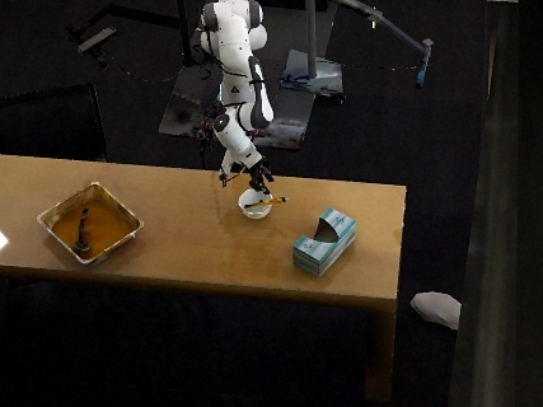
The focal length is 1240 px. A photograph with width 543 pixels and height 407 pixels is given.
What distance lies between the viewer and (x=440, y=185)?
5.77 meters

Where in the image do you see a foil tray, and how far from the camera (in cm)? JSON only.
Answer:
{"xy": [116, 229], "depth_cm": 459.5}

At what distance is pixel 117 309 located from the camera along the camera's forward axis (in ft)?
17.58

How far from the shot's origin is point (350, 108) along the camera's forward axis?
20.115 feet

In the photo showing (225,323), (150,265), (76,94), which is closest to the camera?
(150,265)

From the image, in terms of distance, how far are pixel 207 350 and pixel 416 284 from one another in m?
0.96

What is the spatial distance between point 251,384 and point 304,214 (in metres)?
0.86

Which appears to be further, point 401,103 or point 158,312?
point 401,103

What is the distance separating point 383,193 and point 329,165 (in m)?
1.22

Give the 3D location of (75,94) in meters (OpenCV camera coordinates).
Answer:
(-0.780, -0.433, 4.945)

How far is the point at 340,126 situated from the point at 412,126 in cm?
35.4

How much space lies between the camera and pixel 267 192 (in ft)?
14.75

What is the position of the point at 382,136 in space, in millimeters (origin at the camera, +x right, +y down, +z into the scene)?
(536, -324, 5995)

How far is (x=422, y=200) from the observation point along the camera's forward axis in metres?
5.71

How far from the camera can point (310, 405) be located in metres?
4.90

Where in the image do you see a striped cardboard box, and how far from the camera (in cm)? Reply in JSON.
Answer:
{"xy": [316, 265], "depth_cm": 437.7}

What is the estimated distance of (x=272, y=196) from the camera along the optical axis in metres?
4.68

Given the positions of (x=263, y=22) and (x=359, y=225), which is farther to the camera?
(x=263, y=22)

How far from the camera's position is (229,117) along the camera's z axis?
14.126ft
